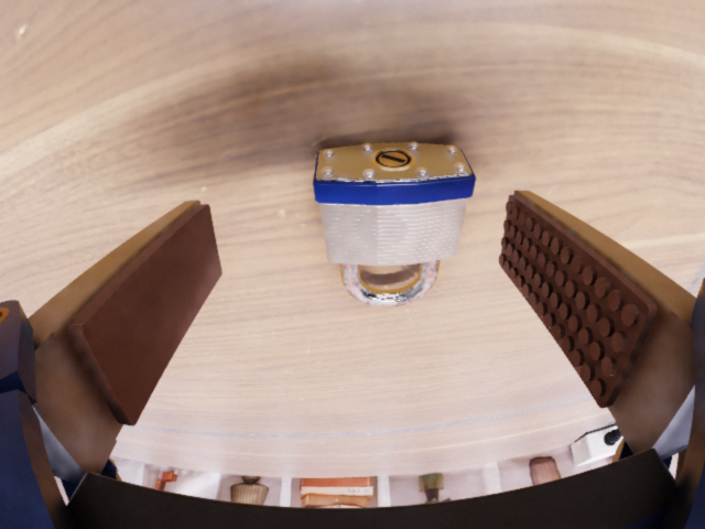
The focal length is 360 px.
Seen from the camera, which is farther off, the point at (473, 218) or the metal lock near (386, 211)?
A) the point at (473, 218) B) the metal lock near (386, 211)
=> A
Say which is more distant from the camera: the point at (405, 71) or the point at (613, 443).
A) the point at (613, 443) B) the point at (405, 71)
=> A
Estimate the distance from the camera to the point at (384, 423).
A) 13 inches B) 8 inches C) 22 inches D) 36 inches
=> A
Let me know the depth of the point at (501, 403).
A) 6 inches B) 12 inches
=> B
